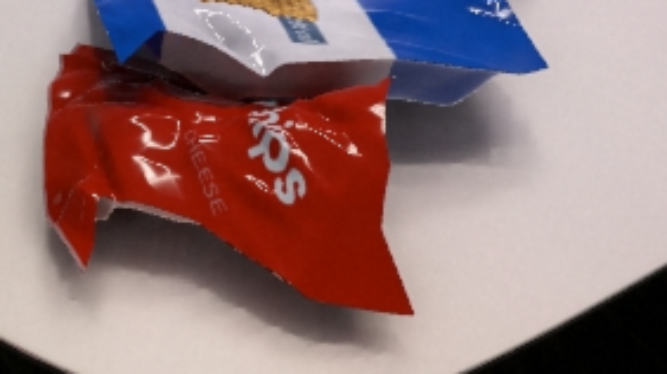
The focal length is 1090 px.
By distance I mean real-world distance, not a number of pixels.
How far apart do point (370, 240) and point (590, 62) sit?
181mm

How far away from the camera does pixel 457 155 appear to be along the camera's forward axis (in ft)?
1.52

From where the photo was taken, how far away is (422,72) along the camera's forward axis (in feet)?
1.42

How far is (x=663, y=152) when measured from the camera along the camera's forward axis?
47.8 centimetres

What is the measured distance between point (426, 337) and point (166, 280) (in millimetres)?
98

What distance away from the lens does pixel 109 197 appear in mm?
385

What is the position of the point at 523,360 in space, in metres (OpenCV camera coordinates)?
(0.230, 0.212, 1.347)

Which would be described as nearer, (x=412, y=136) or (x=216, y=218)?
(x=216, y=218)

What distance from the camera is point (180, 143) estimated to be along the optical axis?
0.40 meters

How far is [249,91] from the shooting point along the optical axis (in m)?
0.43

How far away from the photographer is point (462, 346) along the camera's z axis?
1.306 feet

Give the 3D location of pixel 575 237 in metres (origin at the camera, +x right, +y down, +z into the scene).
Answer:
(0.095, 0.020, 0.440)

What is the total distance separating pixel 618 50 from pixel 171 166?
23.6 cm

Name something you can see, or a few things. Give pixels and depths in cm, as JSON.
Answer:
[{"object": "blue snack bag", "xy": [299, 34], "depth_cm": 42.3}, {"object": "red chips bag", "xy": [209, 150], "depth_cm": 39.3}]

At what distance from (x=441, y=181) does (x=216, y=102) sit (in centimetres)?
10.1

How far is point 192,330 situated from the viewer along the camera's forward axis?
0.39 metres
